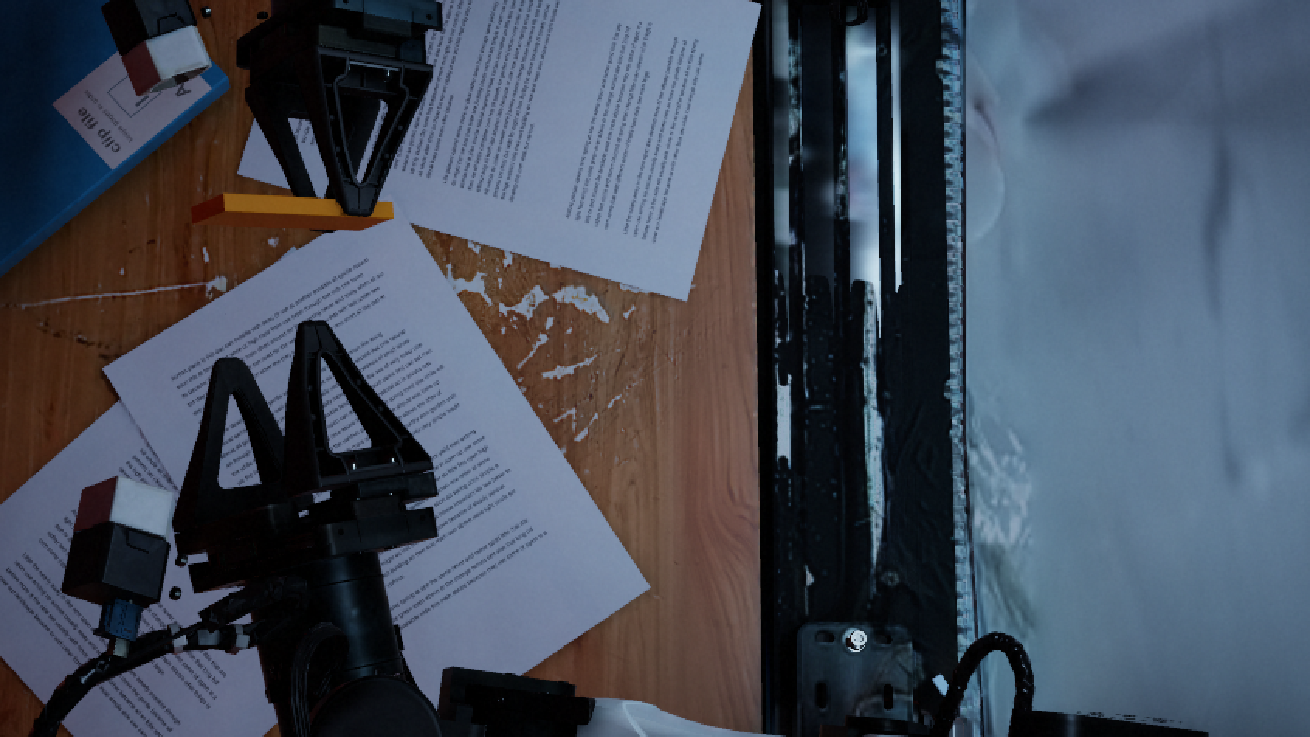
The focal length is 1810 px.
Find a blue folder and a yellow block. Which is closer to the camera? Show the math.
Blue folder: pixel (24, 155), depth ≈ 111.3 cm
Yellow block: pixel (295, 207), depth ≈ 84.5 cm
Compare the depths: 84.5 < 111.3
Closer: yellow block
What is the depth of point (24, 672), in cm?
107.3
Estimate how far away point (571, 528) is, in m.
1.118
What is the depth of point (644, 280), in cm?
115.4
